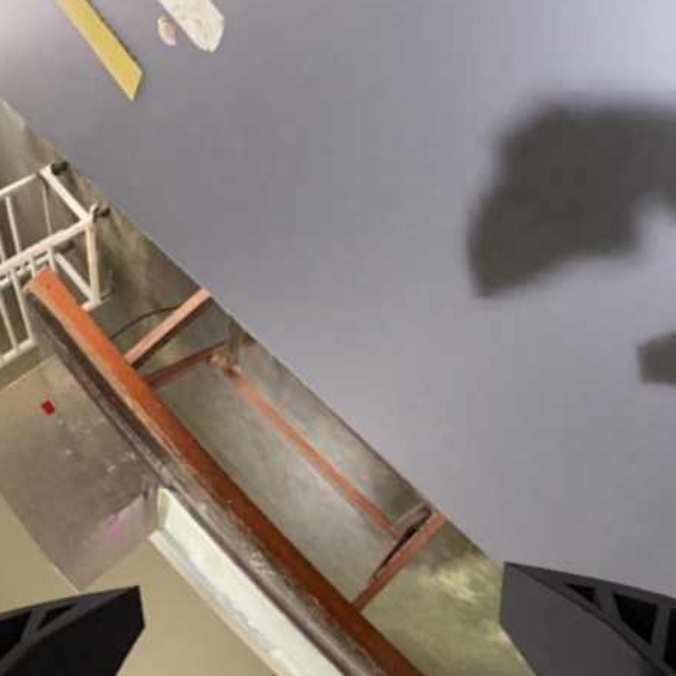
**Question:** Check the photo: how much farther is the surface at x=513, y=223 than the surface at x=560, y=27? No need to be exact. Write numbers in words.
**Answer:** five centimetres

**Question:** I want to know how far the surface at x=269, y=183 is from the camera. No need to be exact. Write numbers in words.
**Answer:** twenty-seven centimetres

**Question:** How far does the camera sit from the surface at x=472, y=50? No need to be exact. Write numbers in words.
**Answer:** seventeen centimetres

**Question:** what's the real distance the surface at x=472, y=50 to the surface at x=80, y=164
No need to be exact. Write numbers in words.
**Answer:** thirty-three centimetres

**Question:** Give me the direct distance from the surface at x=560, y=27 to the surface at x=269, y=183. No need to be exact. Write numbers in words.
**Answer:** sixteen centimetres

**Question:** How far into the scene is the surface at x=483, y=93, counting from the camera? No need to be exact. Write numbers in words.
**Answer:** seventeen centimetres

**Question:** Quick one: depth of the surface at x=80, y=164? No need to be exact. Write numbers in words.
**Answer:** forty centimetres

